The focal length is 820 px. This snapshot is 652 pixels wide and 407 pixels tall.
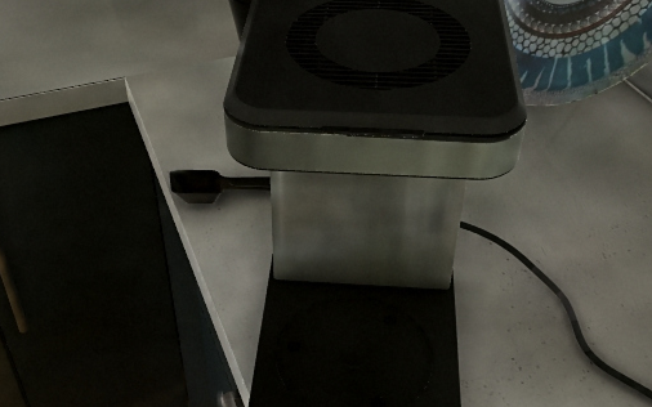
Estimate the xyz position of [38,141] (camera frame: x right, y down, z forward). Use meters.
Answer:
(-0.408, -0.089, 1.143)

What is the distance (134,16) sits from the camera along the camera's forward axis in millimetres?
1256

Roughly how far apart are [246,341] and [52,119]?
541 mm

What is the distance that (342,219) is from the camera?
0.72 metres

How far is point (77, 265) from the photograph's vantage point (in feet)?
4.29

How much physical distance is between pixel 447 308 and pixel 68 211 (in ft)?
2.33

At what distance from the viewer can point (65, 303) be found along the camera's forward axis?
4.419 ft

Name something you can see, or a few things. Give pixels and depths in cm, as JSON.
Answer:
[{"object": "black scoop", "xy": [208, 192], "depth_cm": 92.6}]

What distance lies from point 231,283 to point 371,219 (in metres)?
0.18

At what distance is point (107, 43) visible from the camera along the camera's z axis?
1.19 meters

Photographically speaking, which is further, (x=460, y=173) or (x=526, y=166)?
(x=526, y=166)

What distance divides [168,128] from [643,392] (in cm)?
62.4

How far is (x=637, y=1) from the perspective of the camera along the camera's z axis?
94.6cm

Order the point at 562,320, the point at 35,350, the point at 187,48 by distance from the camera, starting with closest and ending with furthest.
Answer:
1. the point at 562,320
2. the point at 187,48
3. the point at 35,350

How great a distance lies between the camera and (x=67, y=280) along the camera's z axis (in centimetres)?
131.9

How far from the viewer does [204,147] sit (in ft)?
3.27

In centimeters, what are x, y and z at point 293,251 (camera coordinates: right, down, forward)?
(-3.0, 4.4, 74.5)

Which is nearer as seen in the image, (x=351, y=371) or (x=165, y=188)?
(x=351, y=371)
